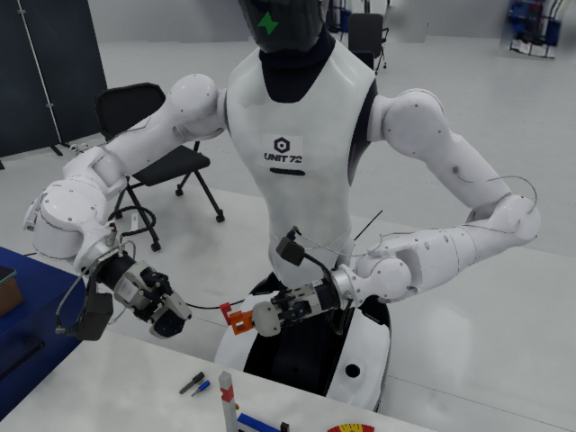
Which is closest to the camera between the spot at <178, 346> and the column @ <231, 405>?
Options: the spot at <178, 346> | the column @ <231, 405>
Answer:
the column @ <231, 405>
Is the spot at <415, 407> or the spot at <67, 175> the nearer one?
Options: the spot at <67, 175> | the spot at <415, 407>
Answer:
the spot at <67, 175>
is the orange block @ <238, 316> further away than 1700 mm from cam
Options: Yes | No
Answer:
No
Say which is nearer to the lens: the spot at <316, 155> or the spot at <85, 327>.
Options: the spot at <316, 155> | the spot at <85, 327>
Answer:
the spot at <85, 327>
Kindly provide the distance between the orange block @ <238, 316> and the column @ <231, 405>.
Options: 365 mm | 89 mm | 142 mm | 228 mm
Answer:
142 mm
